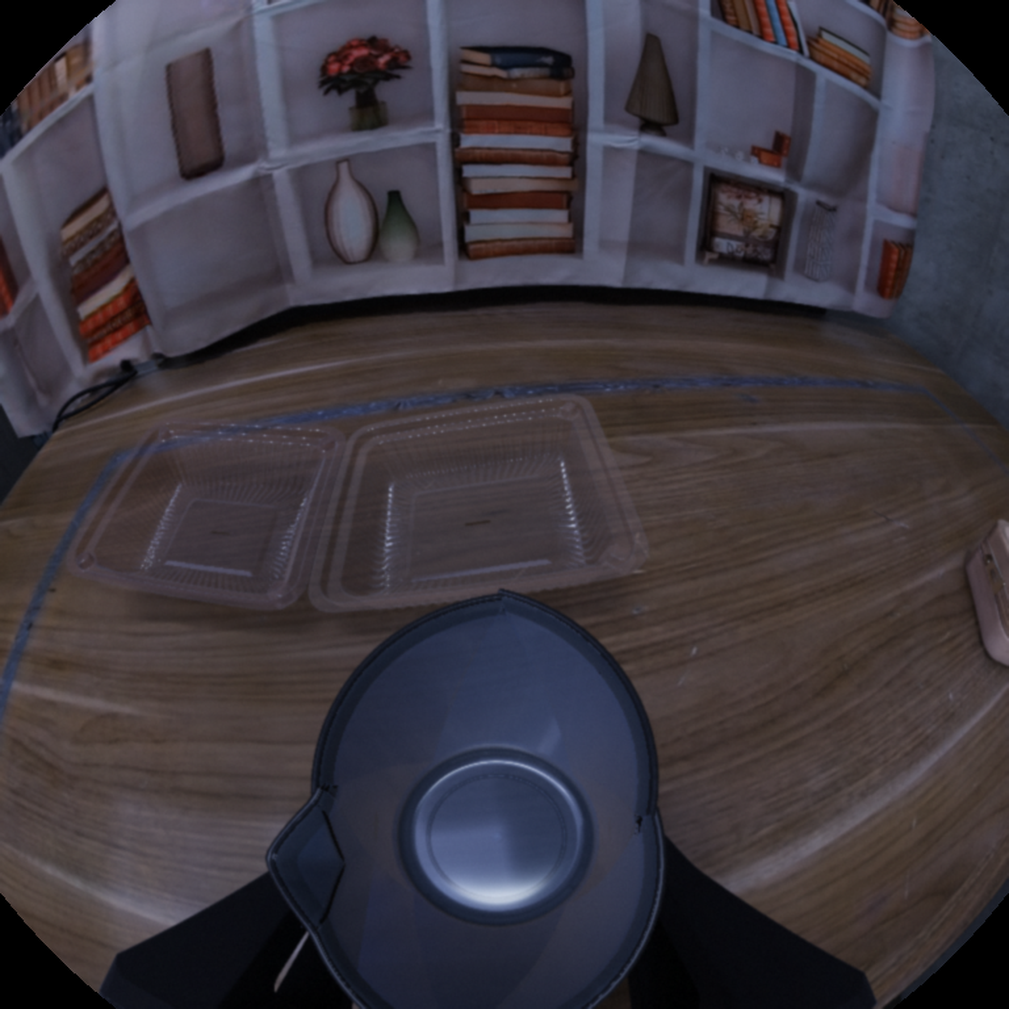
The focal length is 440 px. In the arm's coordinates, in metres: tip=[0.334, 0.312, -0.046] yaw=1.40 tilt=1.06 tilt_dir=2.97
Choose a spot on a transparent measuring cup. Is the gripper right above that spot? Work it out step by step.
Transparent measuring cup: pixel (442, 741)
Spot straight below the gripper: (496, 821)
Gap right in the image ≈ -0.016 m
Gap up in the image ≈ 0.025 m
Image right, in the arm's axes = (cos(yaw), sin(yaw)) = (cos(1.40), sin(1.40)) = (0.170, 0.985)
Image up, in the arm's axes = (-sin(yaw), cos(yaw)) = (-0.985, 0.170)
Move = gap right × image right + gap up × image up = -0.016 × (0.170, 0.985) + 0.025 × (-0.985, 0.170) = (-0.027, -0.012) m
Target = tip + move = (0.334, 0.312) + (-0.027, -0.012) = (0.307, 0.300) m
Length of the move = √((-0.027)² + (-0.012)²) = 0.030 m
Lined up (within 0.02 m)? 0.030 ≥ 0.02, so no
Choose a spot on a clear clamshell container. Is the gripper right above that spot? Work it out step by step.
Clear clamshell container: pixel (214, 474)
Spot straight below the gripper: (496, 821)
Gap right in the image ≈ -0.195 m
Gap up in the image ≈ 0.185 m
Image right, in the arm's axes = (cos(yaw), sin(yaw)) = (cos(1.40), sin(1.40)) = (0.170, 0.985)
Image up, in the arm's axes = (-sin(yaw), cos(yaw)) = (-0.985, 0.170)
Move = gap right × image right + gap up × image up = -0.195 × (0.170, 0.985) + 0.185 × (-0.985, 0.170) = (-0.215, -0.161) m
Target = tip + move = (0.334, 0.312) + (-0.215, -0.161) = (0.119, 0.151) m
Length of the move = √((-0.215)² + (-0.161)²) = 0.269 m
Lined up (within 0.02 m)? 0.269 ≥ 0.02, so no
